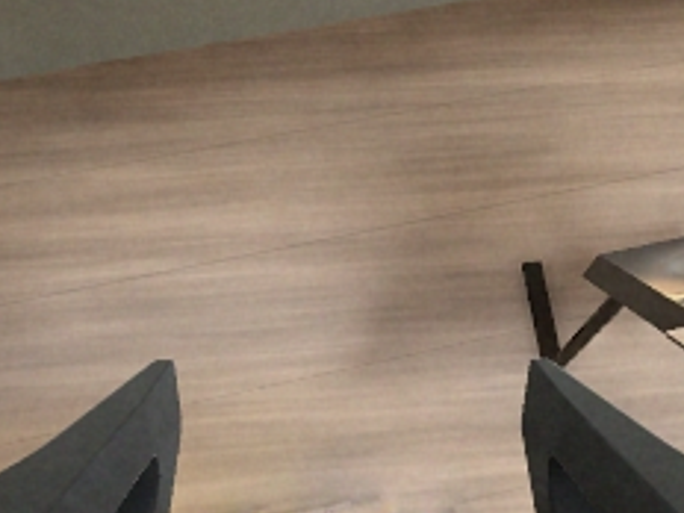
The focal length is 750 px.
**Question:** Range to pixel (538, 305)? Give it in metres. Just the number.
**Answer:** 1.020

**Question:** How much more distant than pixel (611, 446) is pixel (605, 308)? Give it in metres. Just the number.
**Answer:** 0.689

**Question:** Depth estimate for pixel (140, 381), please. Give it in metres. Just the number.
**Answer:** 0.105

**Question:** Looking at this photo, what's the depth of pixel (84, 423)? Give it in metres. Just the number.
**Answer:** 0.091

**Question:** what is distance between pixel (611, 446) and pixel (605, 308)
Give it in metres. Just the number.
**Answer:** 0.731

